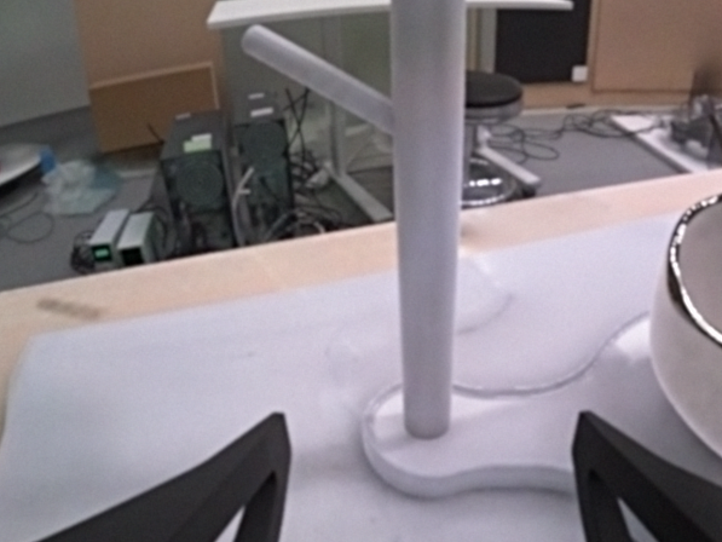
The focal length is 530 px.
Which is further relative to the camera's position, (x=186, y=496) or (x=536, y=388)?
(x=536, y=388)

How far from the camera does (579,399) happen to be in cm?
21.2

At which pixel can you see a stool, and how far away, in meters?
(489, 91), 1.364 meters

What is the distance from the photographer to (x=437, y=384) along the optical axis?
0.18m

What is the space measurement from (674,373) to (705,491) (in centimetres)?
9.9

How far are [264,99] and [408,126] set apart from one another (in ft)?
5.14

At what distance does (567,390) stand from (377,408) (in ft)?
0.27

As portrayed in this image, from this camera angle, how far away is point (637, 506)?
7.9cm

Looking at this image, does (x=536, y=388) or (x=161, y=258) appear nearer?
(x=536, y=388)

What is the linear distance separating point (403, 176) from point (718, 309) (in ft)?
0.59

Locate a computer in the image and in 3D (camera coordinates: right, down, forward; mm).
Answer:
(197, 134), at (-458, -368, 1394)

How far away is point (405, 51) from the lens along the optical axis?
12.3 centimetres

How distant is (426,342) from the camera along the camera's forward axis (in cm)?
17.4

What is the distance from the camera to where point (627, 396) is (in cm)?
20.9

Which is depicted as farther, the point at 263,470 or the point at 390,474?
the point at 390,474

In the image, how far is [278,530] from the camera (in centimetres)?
11.3

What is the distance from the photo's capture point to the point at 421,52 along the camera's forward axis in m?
0.12

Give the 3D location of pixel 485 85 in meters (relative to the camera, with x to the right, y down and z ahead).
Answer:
(0.346, -0.523, 1.403)

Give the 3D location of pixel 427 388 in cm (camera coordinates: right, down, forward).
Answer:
(2.3, 4.2, 18.6)
